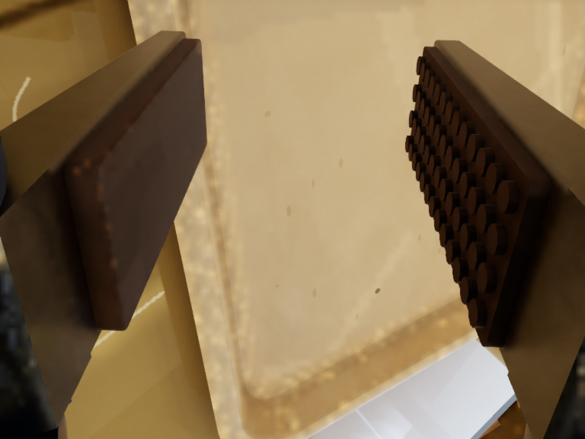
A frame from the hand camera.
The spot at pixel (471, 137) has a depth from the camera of 61 mm.
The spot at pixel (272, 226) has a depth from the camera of 195 mm.
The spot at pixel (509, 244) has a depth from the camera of 52 mm.
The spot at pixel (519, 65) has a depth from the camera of 228 mm.
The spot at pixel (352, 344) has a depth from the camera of 254 mm.
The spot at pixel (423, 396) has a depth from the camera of 323 mm.
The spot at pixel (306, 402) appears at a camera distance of 241 mm.
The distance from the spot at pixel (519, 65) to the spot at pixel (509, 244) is 204 mm.
